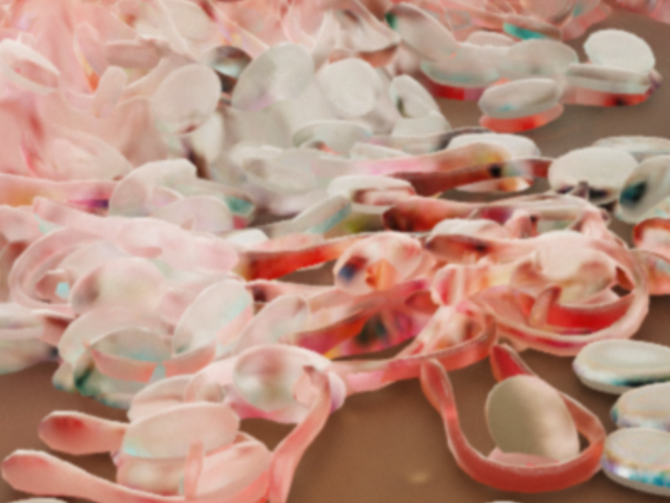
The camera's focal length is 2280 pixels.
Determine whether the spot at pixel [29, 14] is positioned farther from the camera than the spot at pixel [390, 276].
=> Yes
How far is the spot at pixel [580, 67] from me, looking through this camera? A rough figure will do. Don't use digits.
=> Forty-four centimetres
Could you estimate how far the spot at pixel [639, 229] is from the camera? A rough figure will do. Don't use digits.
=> Thirty-eight centimetres
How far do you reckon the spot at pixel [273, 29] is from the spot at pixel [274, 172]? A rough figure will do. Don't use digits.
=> Six centimetres
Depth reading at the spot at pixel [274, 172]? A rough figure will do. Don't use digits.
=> Forty centimetres
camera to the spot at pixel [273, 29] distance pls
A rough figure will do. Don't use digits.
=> Forty-five centimetres
